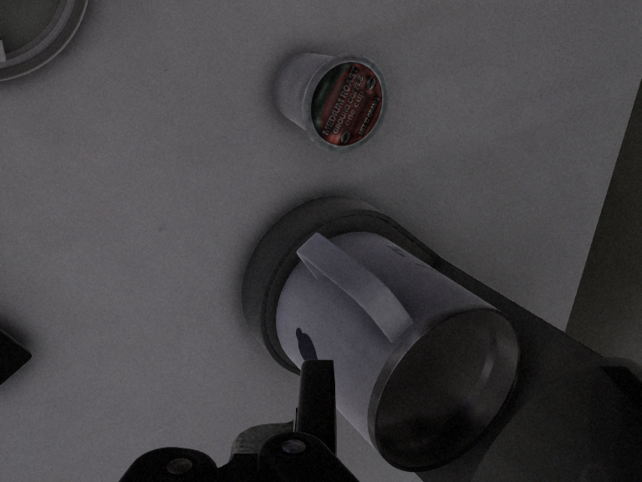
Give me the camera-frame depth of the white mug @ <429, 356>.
Its depth is about 388 mm.

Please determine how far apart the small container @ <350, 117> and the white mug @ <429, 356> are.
Around 143 mm, point to point.

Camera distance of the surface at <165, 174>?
Roughly 349 mm.

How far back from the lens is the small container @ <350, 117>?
Estimated at 339 mm.

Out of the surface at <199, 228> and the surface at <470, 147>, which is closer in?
The surface at <199, 228>.

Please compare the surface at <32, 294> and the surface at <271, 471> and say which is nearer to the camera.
The surface at <271, 471> is closest.

